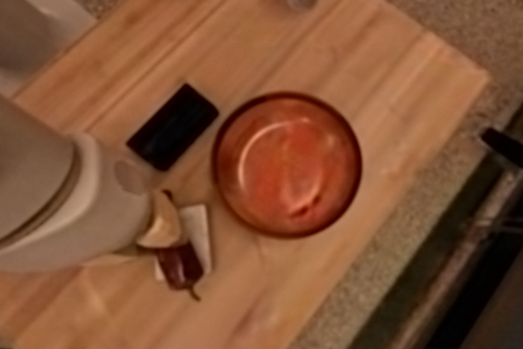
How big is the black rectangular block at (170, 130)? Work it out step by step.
Actual size: about 12.9 cm
Opposite edges: (143, 159), (203, 96)
Size in the image = sqrt((203 - 143)^2 + (159 - 96)^2) = 87 px
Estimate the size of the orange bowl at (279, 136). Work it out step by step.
Actual size: about 21.0 cm
Opposite edges: (209, 165), (363, 165)
Size in the image = 363 - 209 = 154 px
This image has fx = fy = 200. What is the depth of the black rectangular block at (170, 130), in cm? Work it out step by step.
Depth = focal length * actual size / size in the image = 200 * 12.9 / 87 = 29.7 cm
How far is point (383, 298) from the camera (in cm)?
71.7
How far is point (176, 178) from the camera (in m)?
0.313
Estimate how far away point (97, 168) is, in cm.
12.5
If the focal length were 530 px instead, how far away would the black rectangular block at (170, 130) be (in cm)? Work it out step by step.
Depth = focal length * actual size / size in the image = 530 * 12.9 / 87 = 78.6 cm
